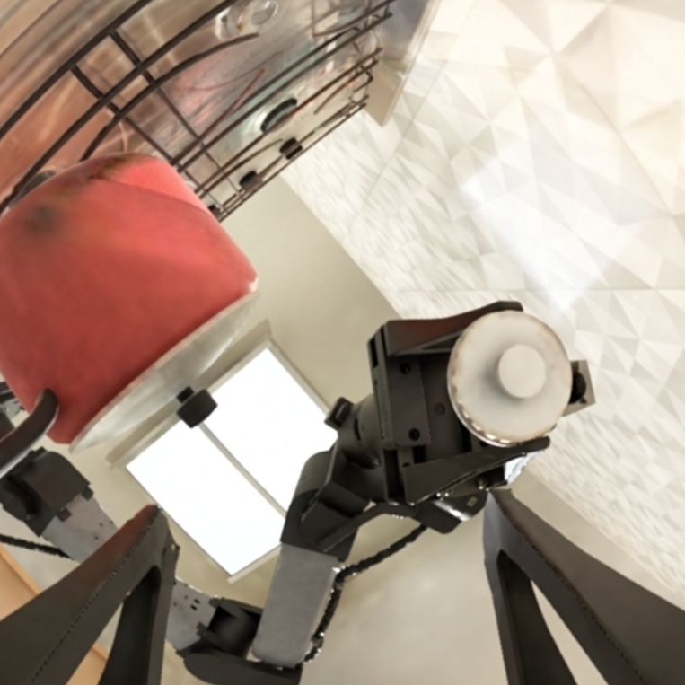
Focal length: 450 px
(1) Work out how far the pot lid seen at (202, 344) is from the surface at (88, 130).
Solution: 18.8 cm
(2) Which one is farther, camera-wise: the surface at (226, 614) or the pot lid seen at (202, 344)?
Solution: the surface at (226, 614)
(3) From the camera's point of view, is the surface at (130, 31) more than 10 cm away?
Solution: yes
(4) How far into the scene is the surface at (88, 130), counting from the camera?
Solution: 26.4 cm
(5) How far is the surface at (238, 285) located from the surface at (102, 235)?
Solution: 8.7 cm
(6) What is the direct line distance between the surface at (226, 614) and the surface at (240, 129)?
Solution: 55.5 cm
